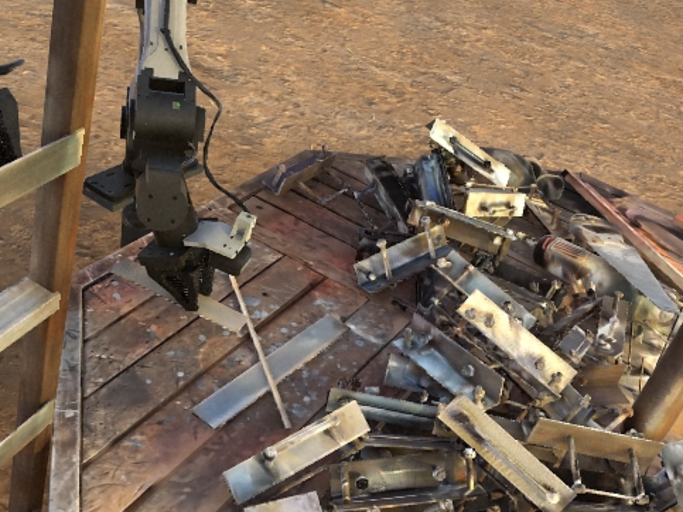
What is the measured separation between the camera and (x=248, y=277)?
4.087 ft

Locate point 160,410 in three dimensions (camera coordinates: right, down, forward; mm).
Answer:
(-215, 184, 994)

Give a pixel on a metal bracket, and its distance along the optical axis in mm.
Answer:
(543, 480), 927 mm

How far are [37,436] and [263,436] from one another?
0.831ft

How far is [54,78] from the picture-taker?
671 mm

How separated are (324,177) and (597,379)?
623 mm

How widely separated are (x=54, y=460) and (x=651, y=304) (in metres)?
0.928

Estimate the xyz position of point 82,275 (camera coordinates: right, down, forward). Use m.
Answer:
(-0.359, 0.027, 1.165)

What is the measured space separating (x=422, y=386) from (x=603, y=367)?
0.909 ft

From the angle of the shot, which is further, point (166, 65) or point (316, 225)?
point (316, 225)

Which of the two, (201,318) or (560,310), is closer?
(201,318)

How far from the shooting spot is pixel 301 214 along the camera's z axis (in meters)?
1.427

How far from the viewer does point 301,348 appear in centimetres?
113.1

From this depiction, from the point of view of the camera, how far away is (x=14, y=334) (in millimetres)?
747

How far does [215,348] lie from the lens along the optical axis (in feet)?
3.622

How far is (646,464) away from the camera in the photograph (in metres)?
1.021

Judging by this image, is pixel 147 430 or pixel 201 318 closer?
pixel 147 430

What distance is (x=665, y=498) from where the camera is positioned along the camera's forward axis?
1.038 metres

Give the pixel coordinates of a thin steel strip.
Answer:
(209,309)
